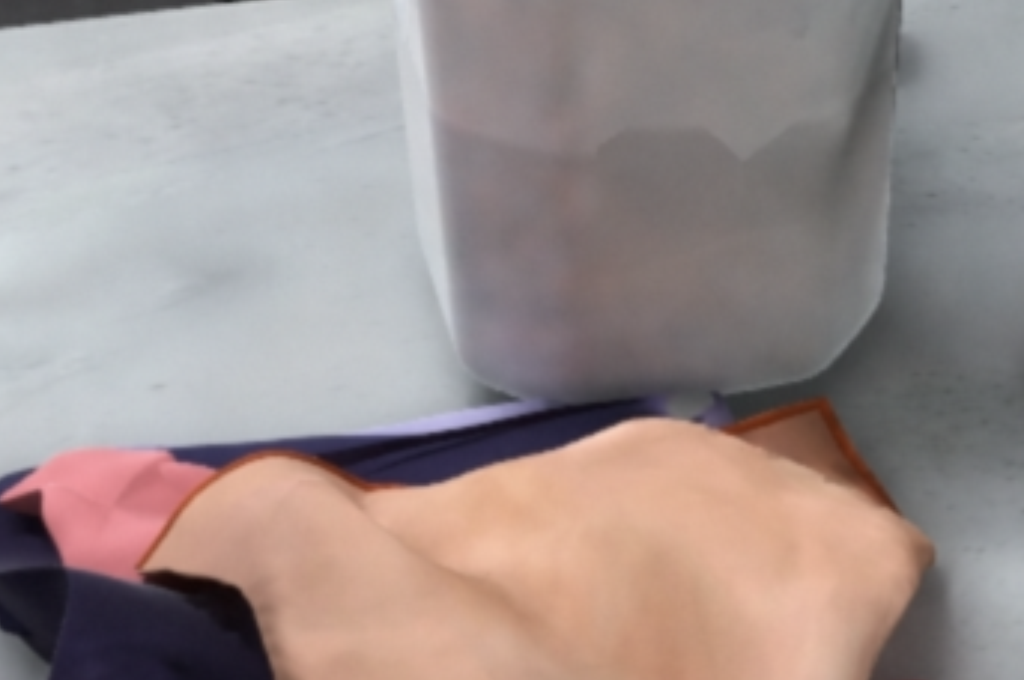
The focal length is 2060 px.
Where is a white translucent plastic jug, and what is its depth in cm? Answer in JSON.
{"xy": [553, 58], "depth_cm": 59.0}
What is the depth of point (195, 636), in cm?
49.9
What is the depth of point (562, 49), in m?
0.587
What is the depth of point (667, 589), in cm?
51.2
